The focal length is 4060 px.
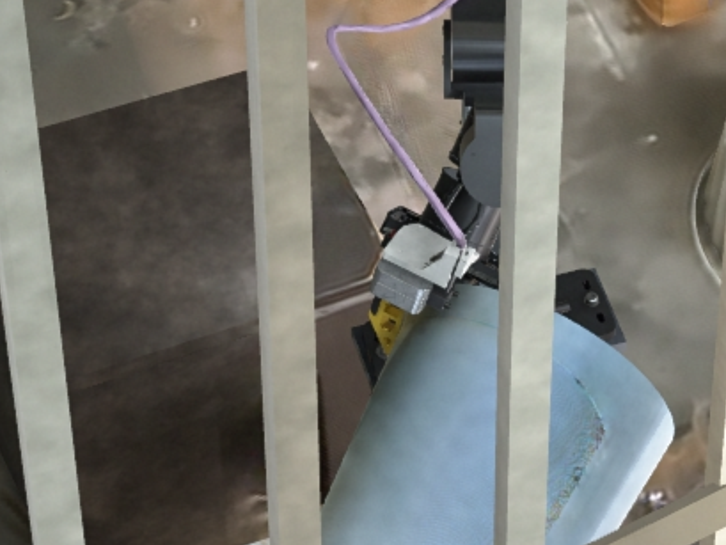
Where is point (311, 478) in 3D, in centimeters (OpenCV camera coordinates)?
(-2.5, 9.9, 195.1)

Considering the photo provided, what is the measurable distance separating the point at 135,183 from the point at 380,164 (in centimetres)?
58.2

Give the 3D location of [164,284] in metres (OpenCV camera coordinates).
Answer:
(-0.181, 0.011, 3.690)

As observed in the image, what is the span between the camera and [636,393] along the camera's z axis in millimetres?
2881

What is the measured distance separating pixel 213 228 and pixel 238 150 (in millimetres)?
97

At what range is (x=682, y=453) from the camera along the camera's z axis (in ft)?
13.306

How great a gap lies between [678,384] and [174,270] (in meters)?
0.649

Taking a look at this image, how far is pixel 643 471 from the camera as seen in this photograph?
290.8 cm

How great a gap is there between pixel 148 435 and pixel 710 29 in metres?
0.969

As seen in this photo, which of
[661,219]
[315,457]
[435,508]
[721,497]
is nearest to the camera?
[315,457]

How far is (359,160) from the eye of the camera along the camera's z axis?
430.4cm

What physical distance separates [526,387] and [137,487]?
1823 mm

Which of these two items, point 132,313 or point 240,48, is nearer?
point 132,313

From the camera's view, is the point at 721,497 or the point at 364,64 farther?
the point at 364,64

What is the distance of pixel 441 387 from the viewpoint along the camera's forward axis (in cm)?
286.5

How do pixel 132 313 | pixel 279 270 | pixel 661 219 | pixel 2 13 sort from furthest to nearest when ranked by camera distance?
1. pixel 661 219
2. pixel 132 313
3. pixel 279 270
4. pixel 2 13

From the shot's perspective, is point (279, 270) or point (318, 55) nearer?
point (279, 270)

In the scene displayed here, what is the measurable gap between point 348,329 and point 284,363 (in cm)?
186.4

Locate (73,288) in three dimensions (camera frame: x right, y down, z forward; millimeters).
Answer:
(-263, 15, 3691)

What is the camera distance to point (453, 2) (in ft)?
9.627

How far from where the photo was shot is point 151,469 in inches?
148.83

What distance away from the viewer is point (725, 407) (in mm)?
2141

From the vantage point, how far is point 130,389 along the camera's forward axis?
3.680m
